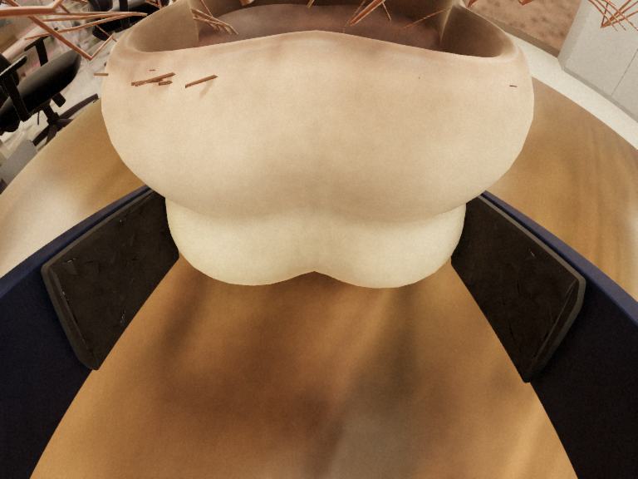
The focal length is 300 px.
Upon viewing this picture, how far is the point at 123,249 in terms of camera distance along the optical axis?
0.198ft

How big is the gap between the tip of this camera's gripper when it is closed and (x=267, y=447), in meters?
0.09

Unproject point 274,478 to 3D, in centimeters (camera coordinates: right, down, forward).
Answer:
(-1.8, 9.6, 9.5)

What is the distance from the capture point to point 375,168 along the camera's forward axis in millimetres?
47

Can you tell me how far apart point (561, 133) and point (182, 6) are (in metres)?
0.30

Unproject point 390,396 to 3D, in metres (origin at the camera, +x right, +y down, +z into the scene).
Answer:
(0.030, 0.065, 0.113)

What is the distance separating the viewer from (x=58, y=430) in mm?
93

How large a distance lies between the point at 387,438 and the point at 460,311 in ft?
0.22

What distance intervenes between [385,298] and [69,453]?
0.592 feet

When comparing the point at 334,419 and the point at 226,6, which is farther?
the point at 334,419

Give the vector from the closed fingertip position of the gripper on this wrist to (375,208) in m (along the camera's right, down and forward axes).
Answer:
(0.012, -0.002, -0.028)

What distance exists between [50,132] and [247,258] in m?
1.97

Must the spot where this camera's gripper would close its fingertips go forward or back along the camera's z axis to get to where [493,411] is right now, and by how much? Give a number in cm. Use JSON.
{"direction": "forward", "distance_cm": 1.9}

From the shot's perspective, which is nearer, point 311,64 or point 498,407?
point 311,64

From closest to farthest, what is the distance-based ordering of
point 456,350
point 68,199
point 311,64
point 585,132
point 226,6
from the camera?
point 311,64, point 226,6, point 456,350, point 68,199, point 585,132

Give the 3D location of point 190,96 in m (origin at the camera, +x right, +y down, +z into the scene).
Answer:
(-0.018, -0.020, 0.036)

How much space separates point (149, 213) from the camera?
0.07 metres

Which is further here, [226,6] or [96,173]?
[96,173]

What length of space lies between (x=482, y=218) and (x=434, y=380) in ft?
0.26

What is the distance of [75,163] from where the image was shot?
18.3 cm

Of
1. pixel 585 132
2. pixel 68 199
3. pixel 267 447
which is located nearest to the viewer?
pixel 267 447

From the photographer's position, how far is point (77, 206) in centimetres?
16.2

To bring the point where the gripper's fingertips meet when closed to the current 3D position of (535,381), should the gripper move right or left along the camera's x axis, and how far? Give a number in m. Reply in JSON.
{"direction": "right", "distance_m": 0.045}

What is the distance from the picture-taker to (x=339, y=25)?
0.07 meters

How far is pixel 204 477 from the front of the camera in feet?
0.30

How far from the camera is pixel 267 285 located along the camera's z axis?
13.8cm

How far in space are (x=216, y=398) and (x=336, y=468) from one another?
58 mm
